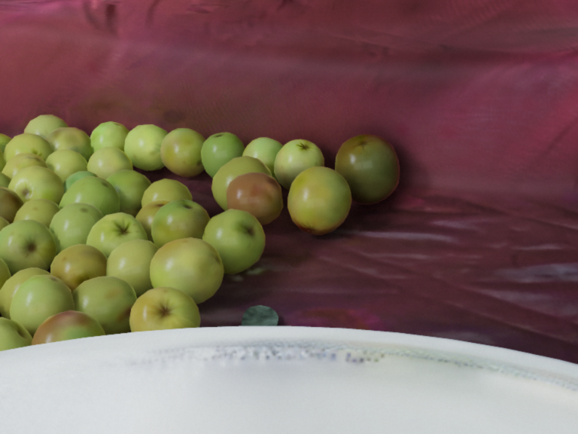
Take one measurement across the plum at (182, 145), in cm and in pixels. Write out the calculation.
True span ≈ 3.2 cm
Edge pixels: (181, 176), (184, 128)
Apparent span = sqrt((184 - 181)^2 + (176 - 128)^2) = 48 px
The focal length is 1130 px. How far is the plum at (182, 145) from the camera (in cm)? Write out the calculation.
Depth = focal length * true span / apparent span = 1130 * 3.2 / 48 = 75.3 cm
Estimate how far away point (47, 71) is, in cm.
78.8
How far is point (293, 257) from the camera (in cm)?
64.1
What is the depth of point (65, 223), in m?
0.630
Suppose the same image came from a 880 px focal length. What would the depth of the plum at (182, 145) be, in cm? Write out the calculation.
Depth = focal length * true span / apparent span = 880 * 3.2 / 48 = 58.7 cm
